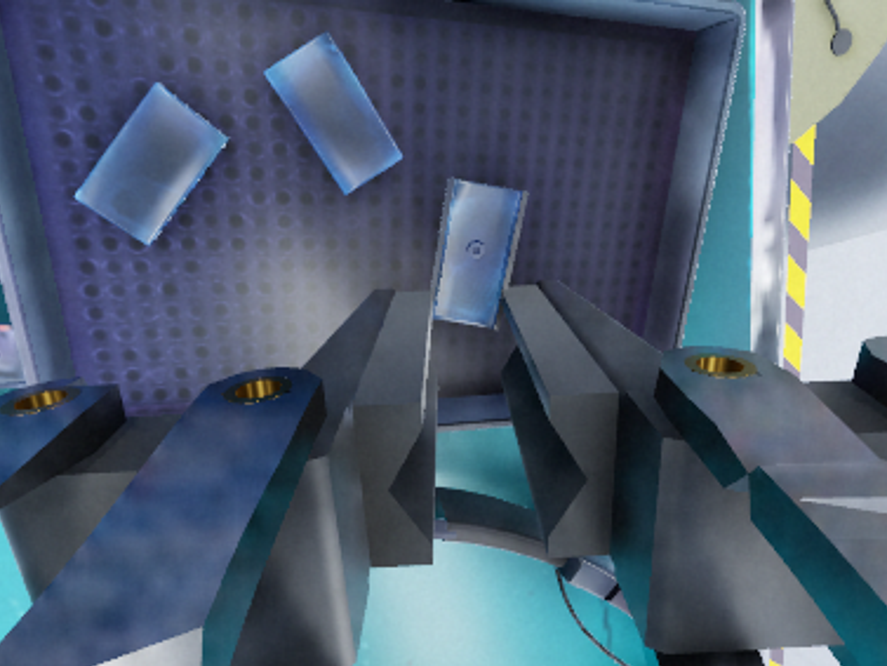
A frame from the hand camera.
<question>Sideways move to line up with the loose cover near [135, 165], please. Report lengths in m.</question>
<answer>0.065 metres to the left.</answer>
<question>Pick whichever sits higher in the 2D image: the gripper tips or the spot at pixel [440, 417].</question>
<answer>In the 2D image, the gripper tips appear higher than the spot at pixel [440, 417].</answer>
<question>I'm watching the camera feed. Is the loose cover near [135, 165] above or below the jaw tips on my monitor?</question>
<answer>In the shot, the loose cover near [135, 165] is above the jaw tips.</answer>
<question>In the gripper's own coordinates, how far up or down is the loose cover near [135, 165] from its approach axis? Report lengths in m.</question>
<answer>Go 0.035 metres up.</answer>
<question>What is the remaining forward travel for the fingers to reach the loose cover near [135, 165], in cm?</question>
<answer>Looks like 0.5 centimetres.</answer>
